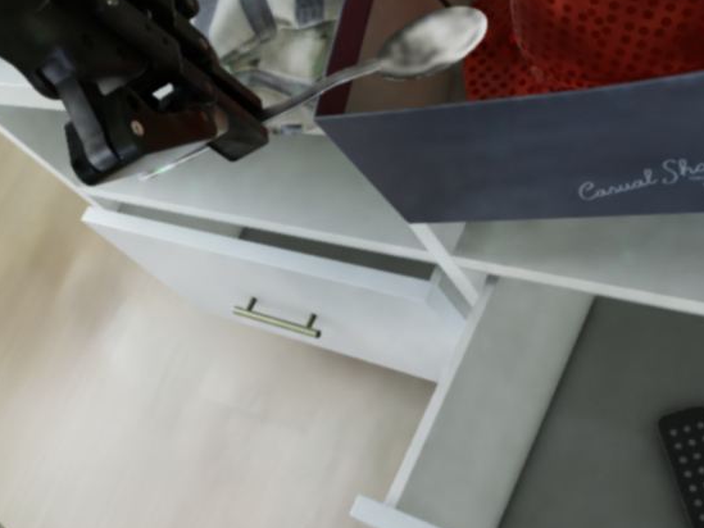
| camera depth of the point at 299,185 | 890 mm. |
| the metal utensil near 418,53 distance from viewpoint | 364 mm. |
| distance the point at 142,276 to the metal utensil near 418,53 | 1273 mm. |
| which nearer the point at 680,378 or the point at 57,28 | The point at 57,28. |
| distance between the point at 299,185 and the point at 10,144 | 1373 mm. |
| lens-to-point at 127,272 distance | 1591 mm. |
